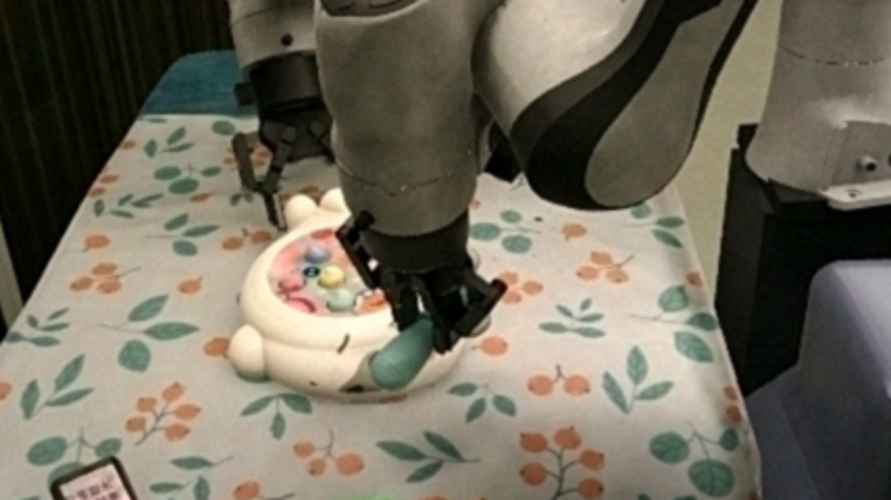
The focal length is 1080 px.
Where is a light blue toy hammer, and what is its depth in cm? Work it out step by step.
Pixel: (392, 373)
Endpoints: (392, 339), (422, 369)
Span in pixels = √((422 - 392)² + (369 - 339)²) = 42 px
True span ≈ 3.1 cm
Distance from the camera = focal length · true span / span in pixels = 1080 · 3.1 / 42 = 79.7 cm
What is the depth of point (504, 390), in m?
0.892
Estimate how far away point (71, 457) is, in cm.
85.3
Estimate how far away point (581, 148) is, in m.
0.540
